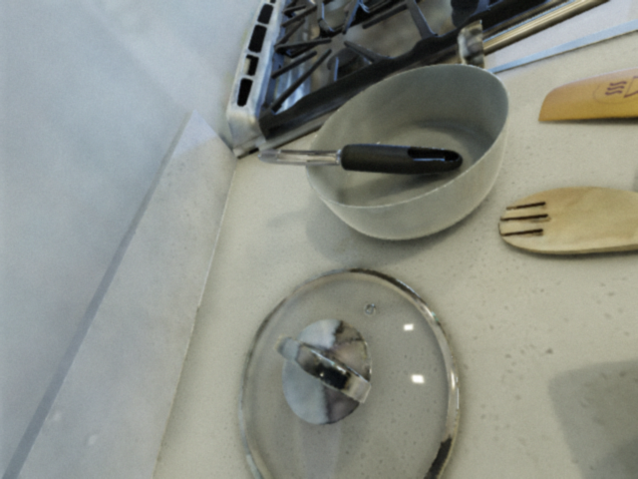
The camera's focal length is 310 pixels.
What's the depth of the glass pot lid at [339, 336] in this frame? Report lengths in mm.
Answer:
228
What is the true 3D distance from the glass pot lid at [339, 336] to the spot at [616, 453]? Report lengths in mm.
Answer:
157
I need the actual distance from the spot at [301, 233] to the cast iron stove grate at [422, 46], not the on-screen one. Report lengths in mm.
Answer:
274
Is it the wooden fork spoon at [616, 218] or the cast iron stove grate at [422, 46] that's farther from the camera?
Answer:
cast iron stove grate
